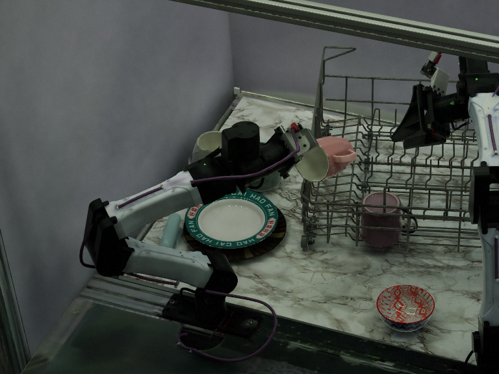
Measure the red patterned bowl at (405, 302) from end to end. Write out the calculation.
Real span ≈ 11.4 cm
Opposite edges: (377, 308), (433, 308)
Apparent span = 433 - 377 = 56 px
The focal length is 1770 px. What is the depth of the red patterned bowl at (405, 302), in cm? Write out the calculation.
Depth = focal length × real span / apparent span = 1770 × 11.4 / 56 = 360.3 cm
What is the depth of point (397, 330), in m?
3.598
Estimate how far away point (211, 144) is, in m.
4.080
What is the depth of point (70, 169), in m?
3.601
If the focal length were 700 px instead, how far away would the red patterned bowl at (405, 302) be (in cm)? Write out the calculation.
Depth = focal length × real span / apparent span = 700 × 11.4 / 56 = 142.5 cm
